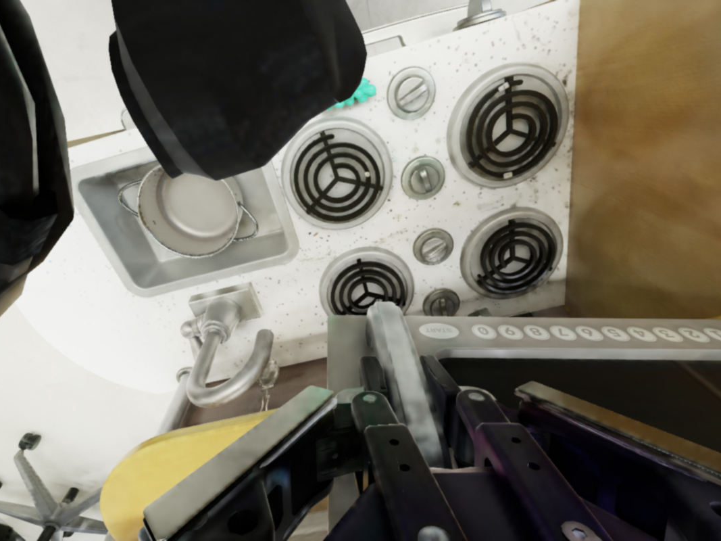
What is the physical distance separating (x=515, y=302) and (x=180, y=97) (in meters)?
0.580

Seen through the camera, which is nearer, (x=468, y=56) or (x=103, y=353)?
(x=468, y=56)

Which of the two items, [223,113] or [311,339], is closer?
[223,113]

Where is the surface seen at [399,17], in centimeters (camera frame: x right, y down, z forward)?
(8.6, -58.7, 84.6)

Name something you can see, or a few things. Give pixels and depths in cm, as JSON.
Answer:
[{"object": "metal pot", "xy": [195, 205], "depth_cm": 50.1}, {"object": "hob knob", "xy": [408, 98], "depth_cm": 38.7}, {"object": "tap spout", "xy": [200, 374], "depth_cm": 37.3}, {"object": "desk chair", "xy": [57, 519], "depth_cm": 135.0}]

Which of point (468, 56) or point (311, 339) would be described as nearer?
point (468, 56)

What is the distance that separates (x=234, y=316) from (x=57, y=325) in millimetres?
282

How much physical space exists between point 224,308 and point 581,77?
493 mm

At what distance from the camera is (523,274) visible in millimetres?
507

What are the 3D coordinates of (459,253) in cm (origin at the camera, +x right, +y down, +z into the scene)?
(13.3, -2.2, 50.3)

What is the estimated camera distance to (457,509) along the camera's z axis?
0.078m

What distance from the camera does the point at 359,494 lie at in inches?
4.26

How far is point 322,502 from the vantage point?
0.332 meters

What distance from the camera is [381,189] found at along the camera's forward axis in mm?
433

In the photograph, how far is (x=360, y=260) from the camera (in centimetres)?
47.8

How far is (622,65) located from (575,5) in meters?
0.090

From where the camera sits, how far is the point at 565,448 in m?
0.111

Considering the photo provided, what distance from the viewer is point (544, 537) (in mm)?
66
